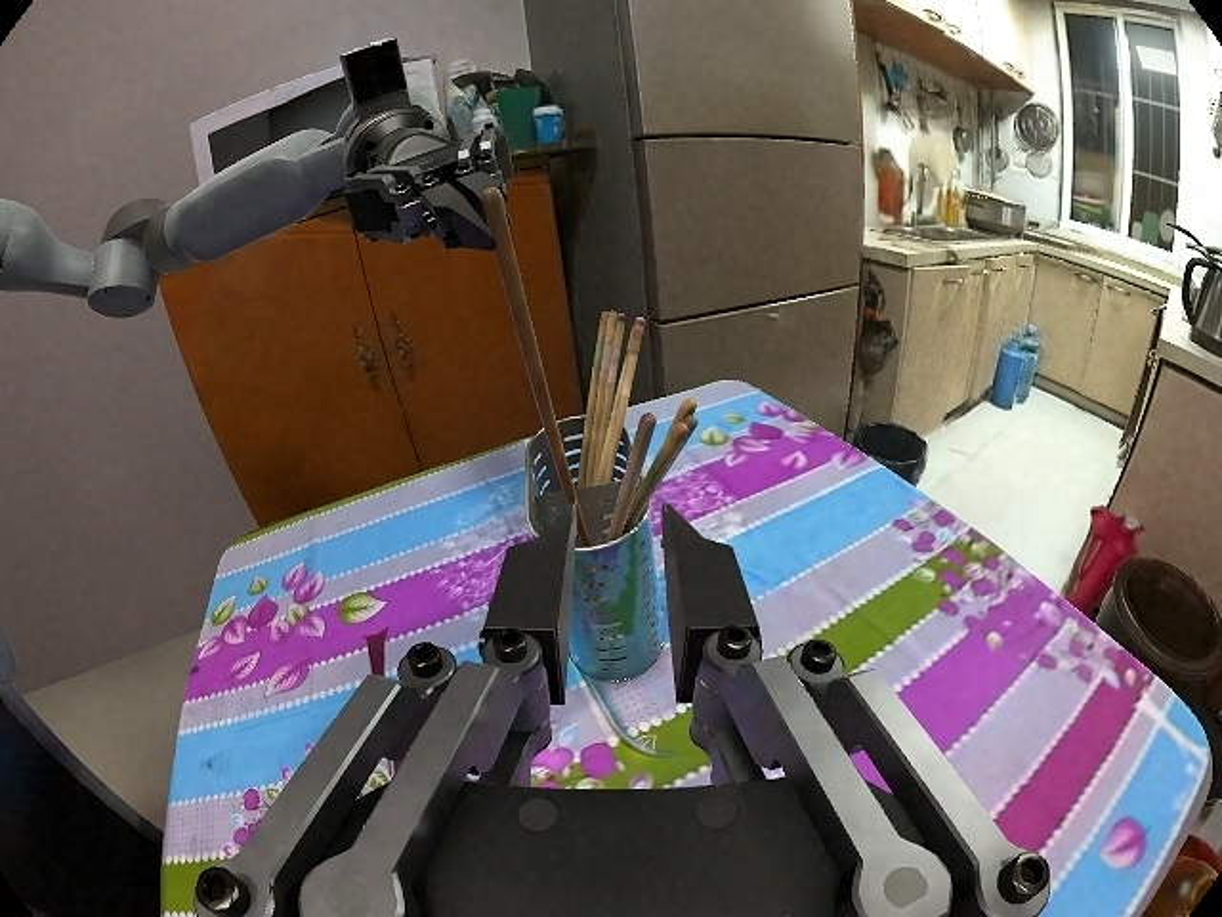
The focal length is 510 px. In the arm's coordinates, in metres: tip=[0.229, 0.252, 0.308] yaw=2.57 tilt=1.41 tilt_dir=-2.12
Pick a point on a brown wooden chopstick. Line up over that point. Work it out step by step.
Brown wooden chopstick: pixel (512, 291)
Going straight down, the gripper lands at: (660, 797)
Offset right in the image ≈ -0.033 m
Offset up in the image ≈ 0.075 m
Image right, in the arm's axes = (cos(yaw), sin(yaw)) = (cos(2.57), sin(2.57)) = (-0.841, 0.541)
Image up, in the arm's axes = (-sin(yaw), cos(yaw)) = (-0.541, -0.841)
Move = offset right · image right + offset up · image up = -0.033 · (-0.841, 0.541) + 0.075 · (-0.541, -0.841) = (-0.013, -0.081) m
New position = tip + move = (0.229, 0.252) + (-0.013, -0.081) = (0.216, 0.171) m
Length of the move = √((-0.013)² + (-0.081)²) = 0.082 m
Lined up before moving (within 0.02 m)? 0.082 ≥ 0.02, so no
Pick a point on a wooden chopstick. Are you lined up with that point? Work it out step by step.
Wooden chopstick: pixel (648, 486)
Going straight down, the gripper lands at: (660, 797)
Offset right in the image ≈ 0.009 m (measured parallel to the ground, though from here the point appears left of the landing spot)
Offset up in the image ≈ 0.094 m
Image right, in the arm's axes = (cos(yaw), sin(yaw)) = (cos(2.57), sin(2.57)) = (-0.841, 0.541)
Image up, in the arm's axes = (-sin(yaw), cos(yaw)) = (-0.541, -0.841)
Move = offset right · image right + offset up · image up = 0.009 · (-0.841, 0.541) + 0.094 · (-0.541, -0.841) = (-0.058, -0.074) m
New position = tip + move = (0.229, 0.252) + (-0.058, -0.074) = (0.171, 0.178) m
Length of the move = √((-0.058)² + (-0.074)²) = 0.094 m
Lined up (within 0.02 m)? 0.094 ≥ 0.02, so no
